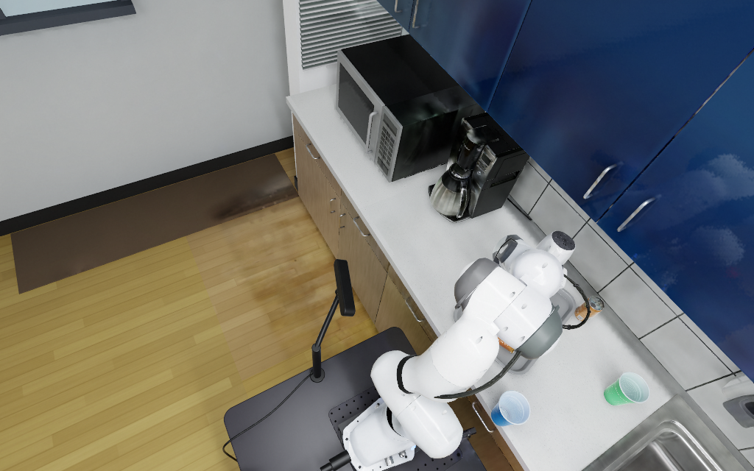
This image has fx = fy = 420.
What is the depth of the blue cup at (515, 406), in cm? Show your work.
Physical size ~ 11.8 cm
Edges: (491, 410), (530, 405)
Apparent size = sqrt((530 - 491)**2 + (410 - 405)**2) = 39 px
Depth = focal length * physical size / apparent size = 420 * 11.8 / 39 = 127.1 cm
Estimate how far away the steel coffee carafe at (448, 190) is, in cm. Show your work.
Physical size ~ 14.4 cm
Edges: (434, 186), (469, 198)
Apparent size = sqrt((469 - 434)**2 + (198 - 186)**2) = 37 px
Depth = focal length * physical size / apparent size = 420 * 14.4 / 37 = 163.5 cm
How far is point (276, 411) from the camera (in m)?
1.277
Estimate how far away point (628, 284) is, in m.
1.451
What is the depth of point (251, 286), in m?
2.376
